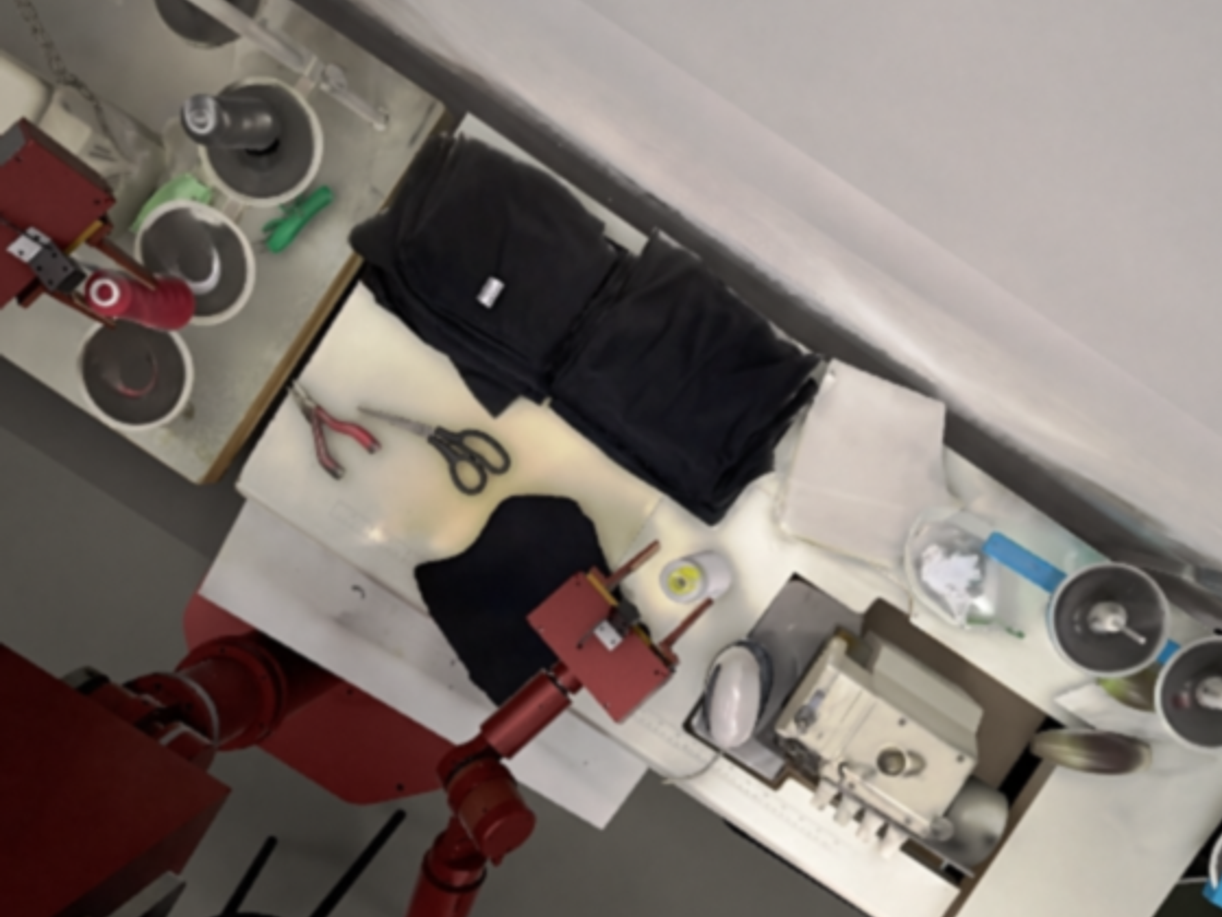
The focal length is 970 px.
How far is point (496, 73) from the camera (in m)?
1.037
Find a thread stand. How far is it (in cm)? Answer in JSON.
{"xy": [1085, 603], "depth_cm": 101.5}
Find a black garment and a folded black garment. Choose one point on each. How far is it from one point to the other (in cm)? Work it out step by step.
Black garment: at (540, 236), depth ≈ 107.4 cm
Folded black garment: at (714, 391), depth ≈ 107.8 cm
Gap in the image plane ≈ 25.7 cm
Depth gap = 107.8 − 107.4 = 0.4 cm
Distance = √(gap in the image plane² + depth gap²) = √(25.7² + 0.4²) = 25.7 cm
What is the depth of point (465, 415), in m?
1.132
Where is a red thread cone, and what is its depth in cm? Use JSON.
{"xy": [125, 304], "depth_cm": 84.6}
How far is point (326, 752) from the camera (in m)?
1.717
